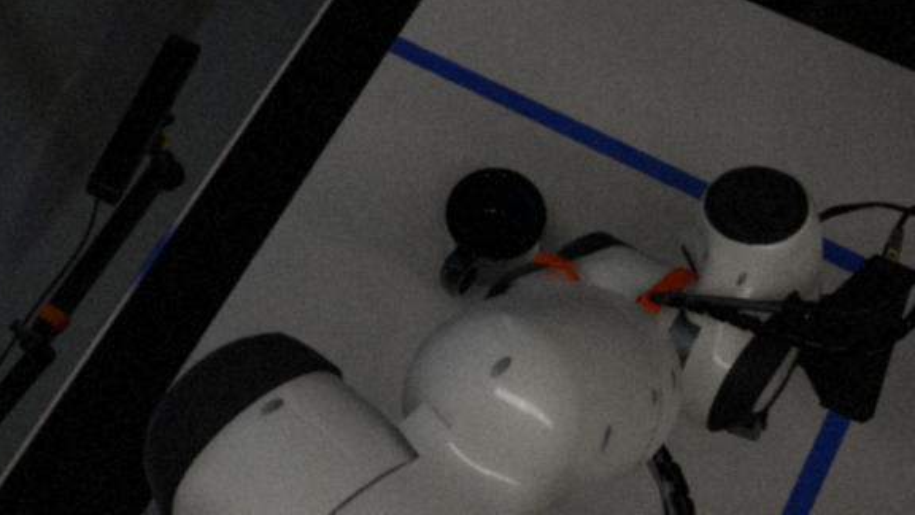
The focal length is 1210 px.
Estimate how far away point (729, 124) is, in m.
1.366
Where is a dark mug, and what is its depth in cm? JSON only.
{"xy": [478, 207], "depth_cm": 131.6}
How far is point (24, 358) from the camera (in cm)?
116.5
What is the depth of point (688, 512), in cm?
73.1
